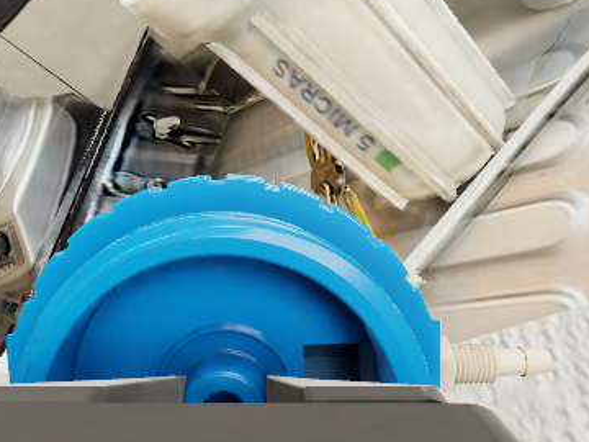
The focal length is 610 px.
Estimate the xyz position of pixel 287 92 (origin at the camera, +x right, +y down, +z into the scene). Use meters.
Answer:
(-0.004, -0.059, 0.283)

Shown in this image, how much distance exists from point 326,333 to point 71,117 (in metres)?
0.508

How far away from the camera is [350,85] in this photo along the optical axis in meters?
0.273

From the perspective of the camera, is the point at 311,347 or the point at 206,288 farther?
the point at 311,347

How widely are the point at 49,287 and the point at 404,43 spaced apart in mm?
186

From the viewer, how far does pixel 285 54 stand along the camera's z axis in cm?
26.1

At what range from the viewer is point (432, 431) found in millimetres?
69

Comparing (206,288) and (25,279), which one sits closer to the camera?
(206,288)

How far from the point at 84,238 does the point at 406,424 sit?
0.098 meters

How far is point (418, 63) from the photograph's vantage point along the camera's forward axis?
276 millimetres

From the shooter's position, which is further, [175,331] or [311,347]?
[311,347]

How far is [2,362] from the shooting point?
156mm

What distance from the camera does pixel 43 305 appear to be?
0.145 meters

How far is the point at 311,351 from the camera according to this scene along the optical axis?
0.175 metres

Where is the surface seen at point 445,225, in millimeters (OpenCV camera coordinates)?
(74, 2, 309)

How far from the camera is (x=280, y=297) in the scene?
15.0 cm
